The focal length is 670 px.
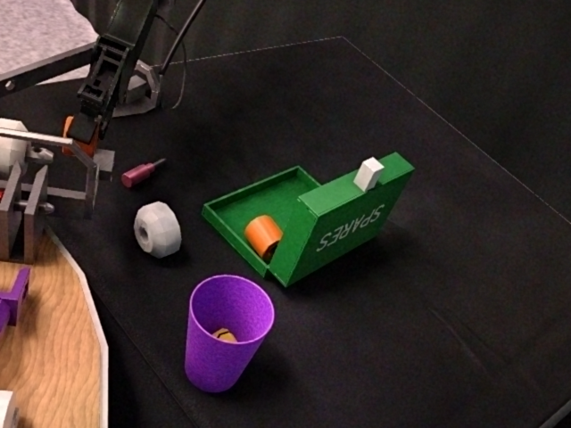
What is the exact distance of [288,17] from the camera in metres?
1.487

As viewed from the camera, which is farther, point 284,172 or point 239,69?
point 239,69

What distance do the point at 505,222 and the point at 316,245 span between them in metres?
0.318

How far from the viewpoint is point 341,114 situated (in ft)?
2.870

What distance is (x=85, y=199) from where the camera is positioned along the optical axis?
0.495 m

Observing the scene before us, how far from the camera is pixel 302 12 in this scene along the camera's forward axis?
1.458m

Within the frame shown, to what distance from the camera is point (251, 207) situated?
69.2 cm

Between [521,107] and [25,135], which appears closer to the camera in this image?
[25,135]

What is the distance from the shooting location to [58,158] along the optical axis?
2.215 ft

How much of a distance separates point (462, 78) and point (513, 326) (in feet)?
2.113

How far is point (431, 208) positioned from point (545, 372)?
226 millimetres

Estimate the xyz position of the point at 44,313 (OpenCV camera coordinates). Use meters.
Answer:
(-0.160, 0.066, 0.443)

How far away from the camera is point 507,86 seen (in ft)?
3.715

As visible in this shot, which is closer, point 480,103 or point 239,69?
point 239,69

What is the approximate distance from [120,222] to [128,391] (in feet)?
0.597

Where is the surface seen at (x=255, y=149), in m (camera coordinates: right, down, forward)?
(-0.035, -0.075, 0.772)

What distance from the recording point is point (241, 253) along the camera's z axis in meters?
0.640
